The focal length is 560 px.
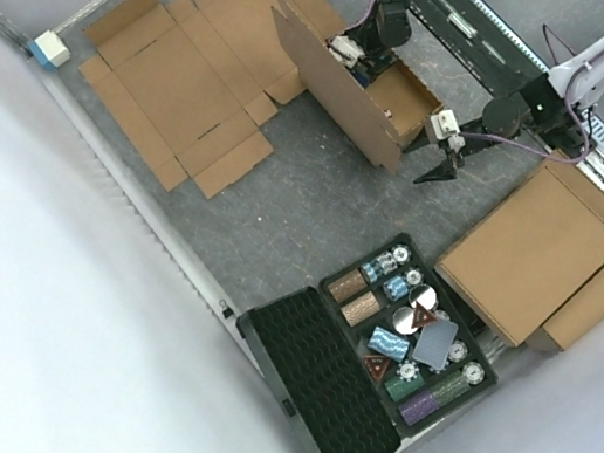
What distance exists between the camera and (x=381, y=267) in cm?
106.1

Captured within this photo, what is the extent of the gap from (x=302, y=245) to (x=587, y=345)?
0.556 meters

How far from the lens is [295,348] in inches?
37.65

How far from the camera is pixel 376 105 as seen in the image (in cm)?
87.7

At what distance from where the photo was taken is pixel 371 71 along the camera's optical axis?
1.061 m

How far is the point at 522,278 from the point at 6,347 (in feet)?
2.497

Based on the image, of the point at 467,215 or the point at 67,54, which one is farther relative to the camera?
the point at 67,54

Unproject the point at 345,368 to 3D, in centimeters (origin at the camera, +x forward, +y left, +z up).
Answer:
(101.9, -8.1, -25.8)

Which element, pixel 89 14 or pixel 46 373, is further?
pixel 89 14

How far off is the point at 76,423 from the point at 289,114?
867 mm

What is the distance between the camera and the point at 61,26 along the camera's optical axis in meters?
1.329

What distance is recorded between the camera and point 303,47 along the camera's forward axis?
1.011 metres

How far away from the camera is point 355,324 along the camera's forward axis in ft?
3.482

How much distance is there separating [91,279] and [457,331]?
65.9cm

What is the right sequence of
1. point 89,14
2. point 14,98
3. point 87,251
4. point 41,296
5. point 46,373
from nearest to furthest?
point 46,373, point 41,296, point 87,251, point 14,98, point 89,14

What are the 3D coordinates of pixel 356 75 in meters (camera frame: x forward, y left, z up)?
(1.166, -0.116, 0.320)

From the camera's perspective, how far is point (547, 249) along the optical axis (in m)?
0.919
